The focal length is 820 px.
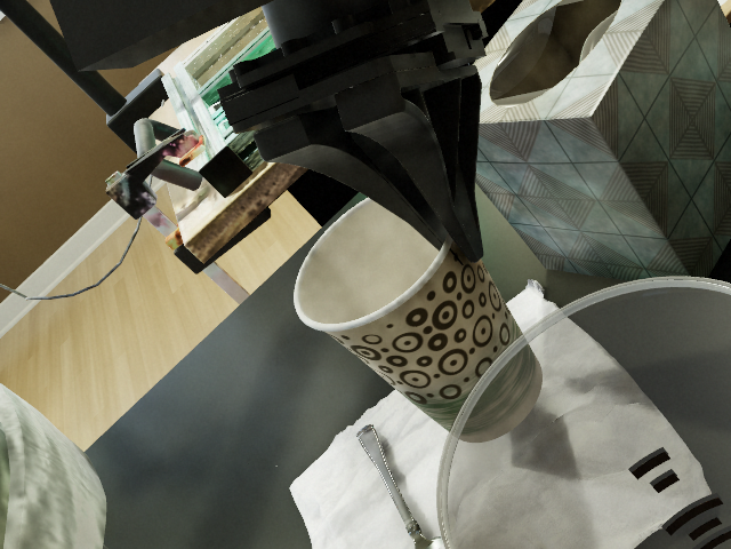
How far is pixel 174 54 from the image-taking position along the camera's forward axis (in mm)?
1408

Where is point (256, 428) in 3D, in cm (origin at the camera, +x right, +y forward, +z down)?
(-8.1, 60.9, 11.3)

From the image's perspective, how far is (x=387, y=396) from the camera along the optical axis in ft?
1.716

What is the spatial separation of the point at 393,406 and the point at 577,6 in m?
0.262

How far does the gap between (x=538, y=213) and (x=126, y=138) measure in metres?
0.899

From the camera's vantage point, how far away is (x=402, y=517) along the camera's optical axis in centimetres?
44.4

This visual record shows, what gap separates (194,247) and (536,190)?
0.434m

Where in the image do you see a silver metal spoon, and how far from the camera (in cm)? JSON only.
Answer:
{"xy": [372, 447], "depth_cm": 50.0}

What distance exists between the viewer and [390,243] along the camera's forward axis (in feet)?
1.363

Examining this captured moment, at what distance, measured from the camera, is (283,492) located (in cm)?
54.1

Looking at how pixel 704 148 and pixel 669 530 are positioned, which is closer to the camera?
pixel 669 530

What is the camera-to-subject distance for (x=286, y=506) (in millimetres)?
530

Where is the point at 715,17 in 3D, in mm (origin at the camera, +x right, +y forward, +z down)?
(176, 414, -129)

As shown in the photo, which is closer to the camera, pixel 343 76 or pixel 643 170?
pixel 343 76

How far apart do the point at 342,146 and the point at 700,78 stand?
0.224 meters

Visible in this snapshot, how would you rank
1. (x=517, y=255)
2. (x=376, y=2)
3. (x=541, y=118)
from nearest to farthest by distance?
(x=376, y=2), (x=541, y=118), (x=517, y=255)

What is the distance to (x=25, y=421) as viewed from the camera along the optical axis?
28.1 cm

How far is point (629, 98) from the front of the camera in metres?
0.381
